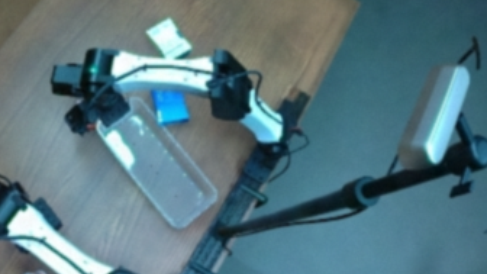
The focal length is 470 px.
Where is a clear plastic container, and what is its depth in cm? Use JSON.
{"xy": [193, 196], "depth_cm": 115.1}
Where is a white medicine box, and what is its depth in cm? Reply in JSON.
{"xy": [164, 42], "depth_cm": 124.5}
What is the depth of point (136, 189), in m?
1.132
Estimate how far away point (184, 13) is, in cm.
133.7
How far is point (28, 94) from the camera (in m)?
1.161
